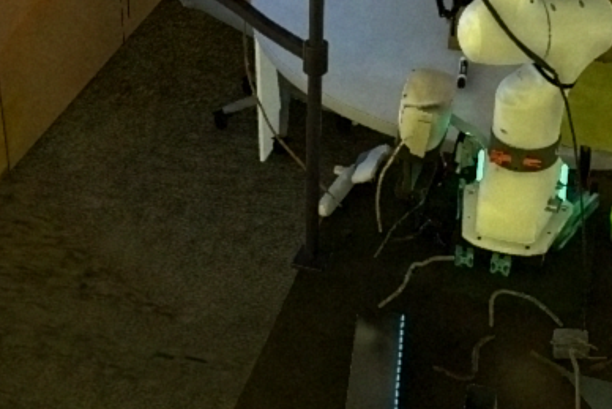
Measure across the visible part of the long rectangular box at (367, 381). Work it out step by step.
Real span ≈ 7.1 cm
Endpoints: (348, 380), (398, 385)
Span in the image = √((398 − 348)² + (385 − 380)²) = 50 px
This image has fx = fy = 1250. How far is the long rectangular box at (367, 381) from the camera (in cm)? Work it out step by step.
Depth = focal length × real span ÷ span in the image = 1250 × 7.1 ÷ 50 = 177.5 cm
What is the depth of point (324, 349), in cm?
191.7
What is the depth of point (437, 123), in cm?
213.6
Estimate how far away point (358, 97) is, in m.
2.631
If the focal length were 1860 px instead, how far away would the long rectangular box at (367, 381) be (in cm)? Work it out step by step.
Depth = focal length × real span ÷ span in the image = 1860 × 7.1 ÷ 50 = 264.1 cm
